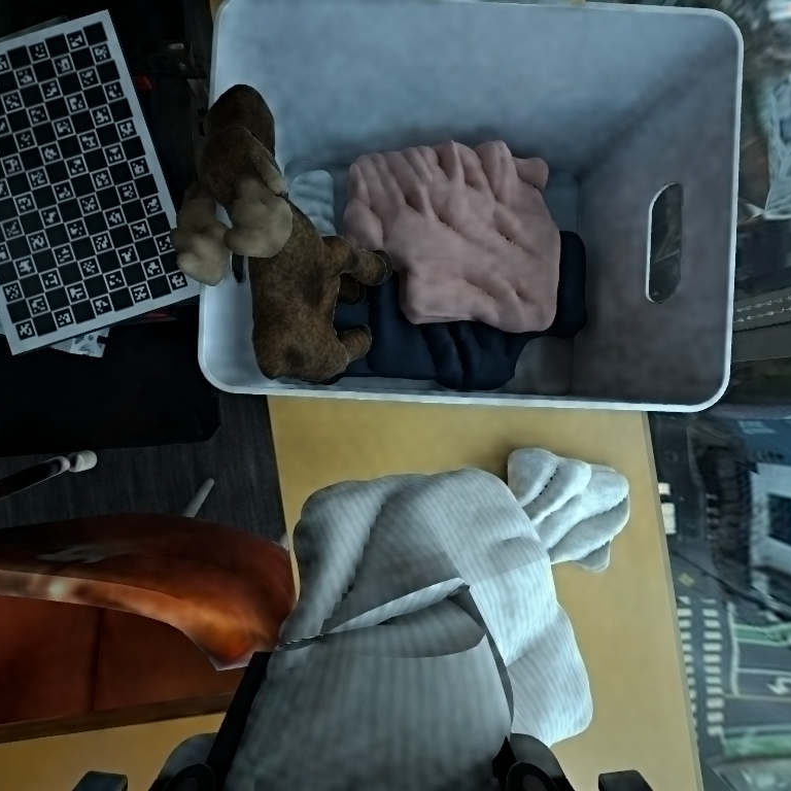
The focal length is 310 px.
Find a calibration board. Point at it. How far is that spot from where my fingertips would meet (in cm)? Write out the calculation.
Where the fingertips would meet: at (363, 659), depth ≈ 12.5 cm
Calibration board: at (46, 95), depth ≈ 31.6 cm
Ahead = object depth − fingertip depth = 31.6 − 12.5 = 19.1 cm
Right of the fingertips ≈ -32.0 cm
Down from the fingertips ≈ -40.7 cm
Distance = √(ahead² + right² + down²) = √(19.1² + (-32.0)² + (-40.7)²) = 55.2 cm
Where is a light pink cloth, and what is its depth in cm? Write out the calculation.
Location: (468, 222)
Opposite edges: (346, 233), (560, 237)
Apparent span = √((560 − 346)² + (237 − 233)²) = 214 px
Physical span ≈ 22.2 cm
Distance from the camera = focal length × physical span / apparent span = 310 × 22.2 / 214 = 32.2 cm
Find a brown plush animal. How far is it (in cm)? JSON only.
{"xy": [242, 134], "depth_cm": 18.3}
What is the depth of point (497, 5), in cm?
22.7
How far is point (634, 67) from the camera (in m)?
0.262
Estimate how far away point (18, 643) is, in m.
0.583
